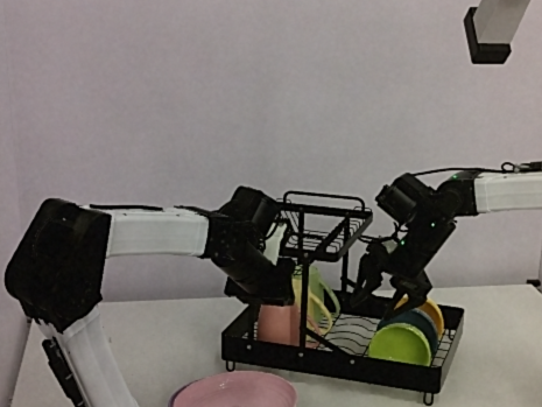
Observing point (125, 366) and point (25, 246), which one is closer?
point (25, 246)

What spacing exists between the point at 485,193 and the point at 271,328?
491mm

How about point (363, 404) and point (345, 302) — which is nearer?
point (363, 404)

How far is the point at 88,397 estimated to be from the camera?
1131 millimetres

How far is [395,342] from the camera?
1636 millimetres

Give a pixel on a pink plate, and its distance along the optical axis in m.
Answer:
(219, 399), 1.527 m

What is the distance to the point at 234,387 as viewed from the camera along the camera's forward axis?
1555 millimetres

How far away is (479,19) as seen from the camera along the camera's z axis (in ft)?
2.92

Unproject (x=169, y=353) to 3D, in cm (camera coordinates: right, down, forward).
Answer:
(-18.9, 28.2, 173.7)

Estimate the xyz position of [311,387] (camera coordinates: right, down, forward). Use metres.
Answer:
(0.072, 0.325, 1.611)

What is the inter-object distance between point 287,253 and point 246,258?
0.28 metres

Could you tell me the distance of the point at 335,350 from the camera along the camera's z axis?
158.6 cm

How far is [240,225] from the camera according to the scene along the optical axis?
1.23m

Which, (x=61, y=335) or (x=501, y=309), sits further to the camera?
(x=501, y=309)

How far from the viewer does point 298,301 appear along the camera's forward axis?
1.71m

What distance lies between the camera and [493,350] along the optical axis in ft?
5.77

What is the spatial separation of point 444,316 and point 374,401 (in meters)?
0.30

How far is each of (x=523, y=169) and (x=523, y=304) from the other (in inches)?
28.39
